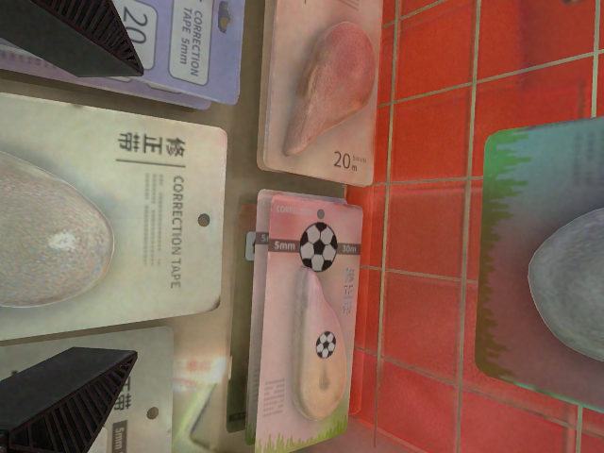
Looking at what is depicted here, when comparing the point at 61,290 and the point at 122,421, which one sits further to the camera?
the point at 122,421

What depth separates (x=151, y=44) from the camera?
0.198 metres

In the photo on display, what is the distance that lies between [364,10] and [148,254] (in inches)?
8.94

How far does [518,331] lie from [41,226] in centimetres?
16.8

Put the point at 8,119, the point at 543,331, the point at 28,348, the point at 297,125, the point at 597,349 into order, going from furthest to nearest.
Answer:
1. the point at 297,125
2. the point at 28,348
3. the point at 8,119
4. the point at 543,331
5. the point at 597,349

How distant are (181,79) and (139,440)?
0.188m

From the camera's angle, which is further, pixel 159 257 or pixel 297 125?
pixel 297 125

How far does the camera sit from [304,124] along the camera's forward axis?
0.259m

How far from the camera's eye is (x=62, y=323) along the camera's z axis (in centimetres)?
17.7

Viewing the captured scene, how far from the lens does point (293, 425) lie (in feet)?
0.912

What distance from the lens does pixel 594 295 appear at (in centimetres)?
10.8

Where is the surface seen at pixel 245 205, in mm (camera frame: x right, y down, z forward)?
(-37, -14, 285)

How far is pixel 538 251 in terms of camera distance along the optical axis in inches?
4.81

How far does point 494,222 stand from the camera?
0.465 feet

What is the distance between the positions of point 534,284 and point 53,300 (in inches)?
6.55

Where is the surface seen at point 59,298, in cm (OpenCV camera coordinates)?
(-9.3, 2.8, 16.8)

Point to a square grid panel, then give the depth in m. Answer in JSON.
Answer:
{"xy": [580, 430], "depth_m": 0.213}

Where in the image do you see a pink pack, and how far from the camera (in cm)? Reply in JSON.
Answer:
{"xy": [320, 109], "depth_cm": 26.5}

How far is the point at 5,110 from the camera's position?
0.163 metres
